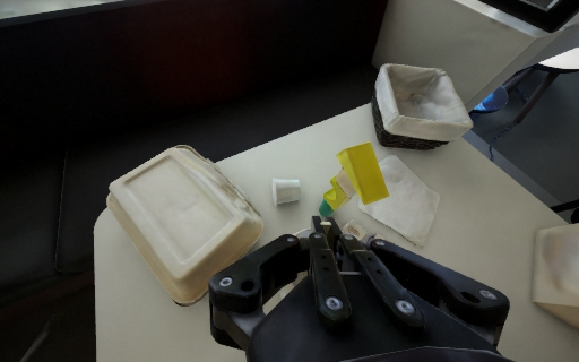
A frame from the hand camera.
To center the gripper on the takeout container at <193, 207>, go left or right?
Confirmed: left.

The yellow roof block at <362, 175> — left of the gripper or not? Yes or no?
no

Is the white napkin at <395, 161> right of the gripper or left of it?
Right, I think.

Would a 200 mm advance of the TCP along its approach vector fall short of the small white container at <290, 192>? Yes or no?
no

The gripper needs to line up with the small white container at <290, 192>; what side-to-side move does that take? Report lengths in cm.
That's 3 cm to the left.

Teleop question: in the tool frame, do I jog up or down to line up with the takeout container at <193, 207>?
Shift down.

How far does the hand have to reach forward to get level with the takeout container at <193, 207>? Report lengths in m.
Approx. 0.08 m.

